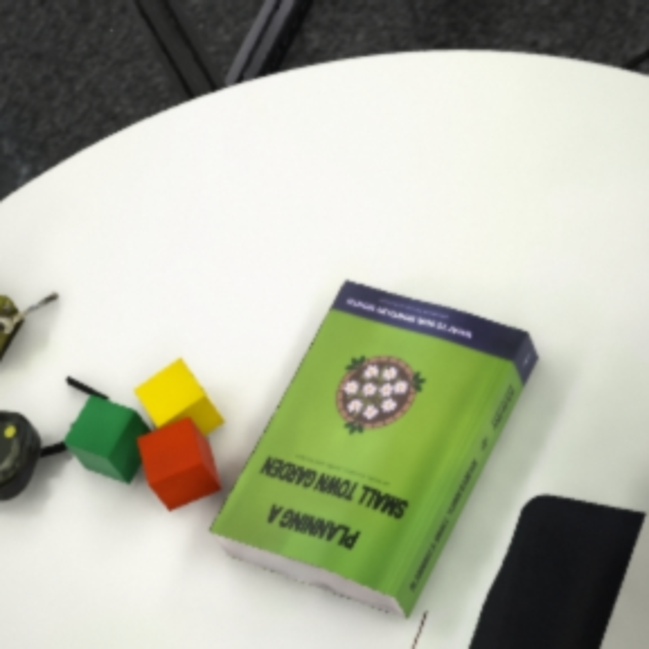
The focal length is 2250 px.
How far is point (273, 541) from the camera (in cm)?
181.1
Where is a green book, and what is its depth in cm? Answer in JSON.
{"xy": [427, 420], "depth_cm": 183.2}
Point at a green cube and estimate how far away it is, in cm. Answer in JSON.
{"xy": [104, 422], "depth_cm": 192.7}
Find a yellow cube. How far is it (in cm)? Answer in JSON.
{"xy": [176, 390], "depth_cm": 192.1}
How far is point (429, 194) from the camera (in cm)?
201.2
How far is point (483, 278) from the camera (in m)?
1.95
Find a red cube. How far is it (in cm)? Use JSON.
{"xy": [185, 451], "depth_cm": 188.5}
